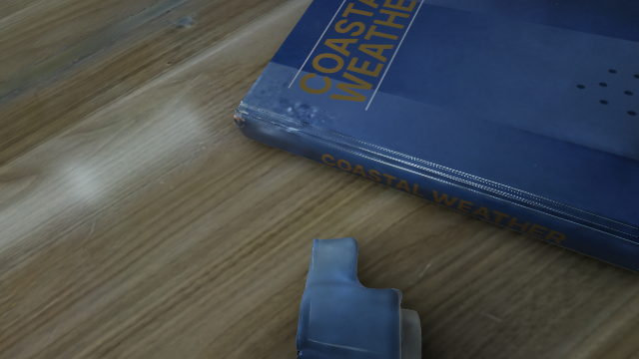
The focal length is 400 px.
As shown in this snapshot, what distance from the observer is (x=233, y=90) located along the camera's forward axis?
277mm

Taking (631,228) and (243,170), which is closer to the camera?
(631,228)

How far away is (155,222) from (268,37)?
0.159 m

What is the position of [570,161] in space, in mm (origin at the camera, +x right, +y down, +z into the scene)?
(122, -9, 193)

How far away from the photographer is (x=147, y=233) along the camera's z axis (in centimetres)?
23.0

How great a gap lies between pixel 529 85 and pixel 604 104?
37 millimetres

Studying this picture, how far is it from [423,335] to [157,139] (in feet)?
0.660

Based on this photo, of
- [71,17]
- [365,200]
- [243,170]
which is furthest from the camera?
[71,17]

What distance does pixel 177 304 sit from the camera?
20.7 cm

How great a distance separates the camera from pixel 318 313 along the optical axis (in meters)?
0.136

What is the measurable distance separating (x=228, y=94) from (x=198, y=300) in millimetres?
140

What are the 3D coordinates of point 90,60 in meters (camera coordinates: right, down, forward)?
(-0.180, -0.094, 0.313)

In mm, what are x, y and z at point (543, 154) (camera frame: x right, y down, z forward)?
(111, -13, 197)

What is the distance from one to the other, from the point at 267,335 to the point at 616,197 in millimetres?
174

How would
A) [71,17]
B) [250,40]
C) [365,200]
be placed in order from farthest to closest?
[71,17] > [250,40] > [365,200]

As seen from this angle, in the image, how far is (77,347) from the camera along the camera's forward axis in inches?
7.98

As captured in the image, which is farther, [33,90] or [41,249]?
[33,90]

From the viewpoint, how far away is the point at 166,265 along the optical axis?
21.8 centimetres

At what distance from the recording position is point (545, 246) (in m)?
0.197

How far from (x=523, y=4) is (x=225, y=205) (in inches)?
8.73

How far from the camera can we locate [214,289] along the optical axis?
208 millimetres

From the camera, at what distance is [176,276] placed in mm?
215

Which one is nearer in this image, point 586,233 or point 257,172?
point 586,233
